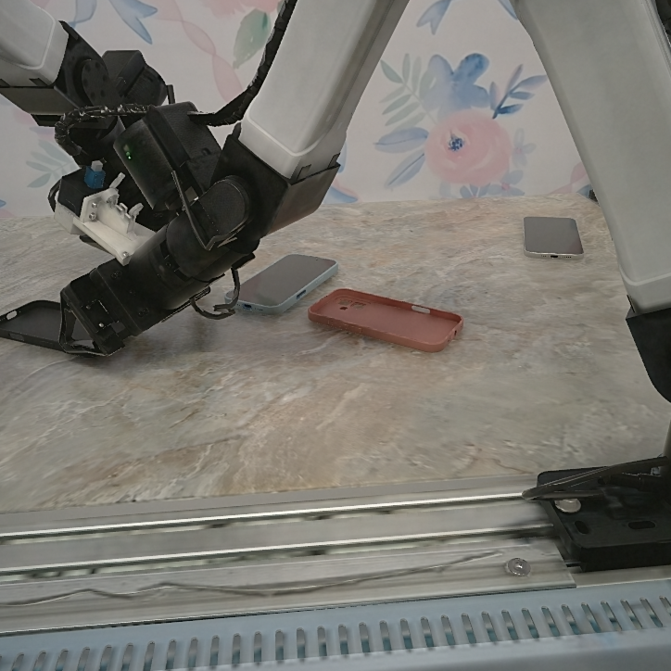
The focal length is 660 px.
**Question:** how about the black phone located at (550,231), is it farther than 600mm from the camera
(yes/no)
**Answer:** yes

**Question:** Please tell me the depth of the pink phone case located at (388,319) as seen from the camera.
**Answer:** 672mm.

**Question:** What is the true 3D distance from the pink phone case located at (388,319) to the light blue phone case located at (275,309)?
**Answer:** Approximately 119mm.

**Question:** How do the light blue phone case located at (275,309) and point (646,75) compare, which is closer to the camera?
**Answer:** It looks like point (646,75) is nearer.

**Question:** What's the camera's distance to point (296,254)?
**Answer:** The depth is 822mm.

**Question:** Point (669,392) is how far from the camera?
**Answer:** Roughly 363mm from the viewpoint.

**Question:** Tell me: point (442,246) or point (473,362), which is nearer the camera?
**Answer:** That would be point (473,362).

